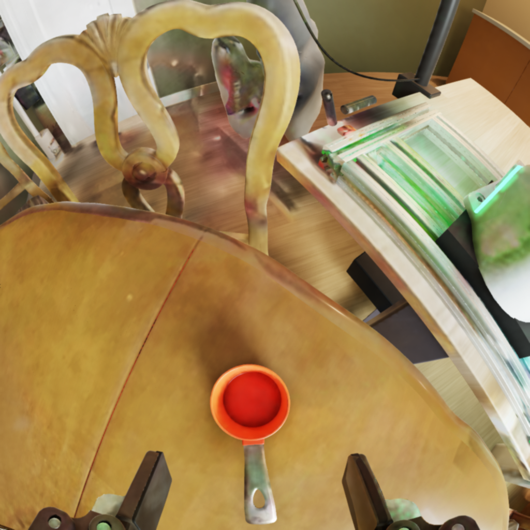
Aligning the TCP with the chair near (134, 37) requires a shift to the left.
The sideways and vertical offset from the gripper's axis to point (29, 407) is 24.2 cm left and 7.5 cm down.
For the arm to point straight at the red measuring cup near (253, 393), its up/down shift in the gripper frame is 3.1 cm down.
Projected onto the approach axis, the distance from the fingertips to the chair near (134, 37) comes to 16.4 cm.
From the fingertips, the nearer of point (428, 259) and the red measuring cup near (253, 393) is the red measuring cup near (253, 393).
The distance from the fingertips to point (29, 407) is 26.3 cm.
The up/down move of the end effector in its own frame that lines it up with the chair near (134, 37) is 32.6 cm up.
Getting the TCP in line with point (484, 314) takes 22.9 cm right and 1.7 cm up.
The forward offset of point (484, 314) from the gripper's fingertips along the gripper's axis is 11.6 cm.
